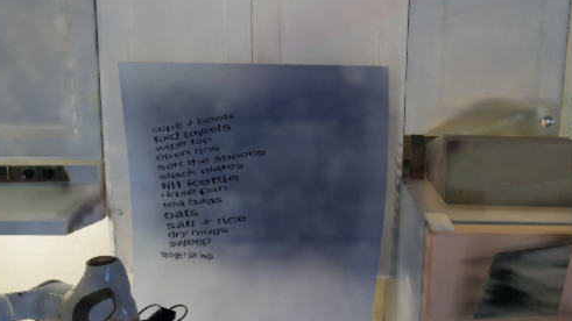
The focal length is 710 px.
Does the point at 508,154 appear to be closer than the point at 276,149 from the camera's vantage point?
Yes

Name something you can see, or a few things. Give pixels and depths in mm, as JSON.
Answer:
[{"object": "cabinet door", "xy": [30, 44], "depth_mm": 1763}, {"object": "rectangular container", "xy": [524, 170], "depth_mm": 1441}]

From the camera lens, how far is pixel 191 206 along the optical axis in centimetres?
180.8

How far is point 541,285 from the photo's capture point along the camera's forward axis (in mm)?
1264

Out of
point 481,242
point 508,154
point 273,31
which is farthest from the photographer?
point 273,31

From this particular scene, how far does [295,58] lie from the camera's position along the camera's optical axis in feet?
5.70

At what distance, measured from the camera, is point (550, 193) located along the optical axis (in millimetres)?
1441

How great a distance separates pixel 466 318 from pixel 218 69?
850 millimetres

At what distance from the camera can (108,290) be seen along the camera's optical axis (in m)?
1.52

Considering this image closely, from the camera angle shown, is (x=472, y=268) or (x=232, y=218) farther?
(x=232, y=218)

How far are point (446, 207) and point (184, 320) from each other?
782 millimetres

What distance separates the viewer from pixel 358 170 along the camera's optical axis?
177.3 cm

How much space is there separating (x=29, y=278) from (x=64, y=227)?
0.63 metres

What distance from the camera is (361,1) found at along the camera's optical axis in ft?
5.59

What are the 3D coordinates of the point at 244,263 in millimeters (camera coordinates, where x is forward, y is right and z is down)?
(1831, -109, 268)

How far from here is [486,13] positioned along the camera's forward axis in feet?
5.55

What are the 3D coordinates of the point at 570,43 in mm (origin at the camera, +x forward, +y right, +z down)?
(1696, 685, -282)

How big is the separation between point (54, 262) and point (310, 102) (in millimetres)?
1009
